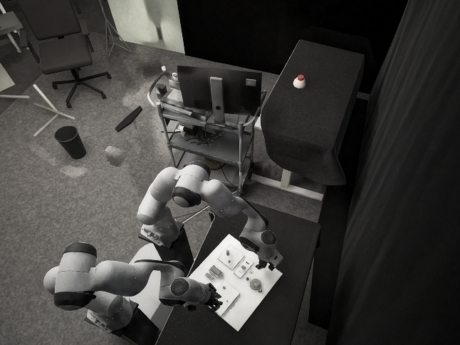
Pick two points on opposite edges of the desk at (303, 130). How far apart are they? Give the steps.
True size ≈ 137.5 cm
Edge pixels: (294, 193), (317, 43)
Size in pixels = √((317 − 294)² + (193 − 43)²) = 152 px
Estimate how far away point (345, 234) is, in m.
2.799
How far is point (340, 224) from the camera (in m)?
2.854
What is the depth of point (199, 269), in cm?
178.8
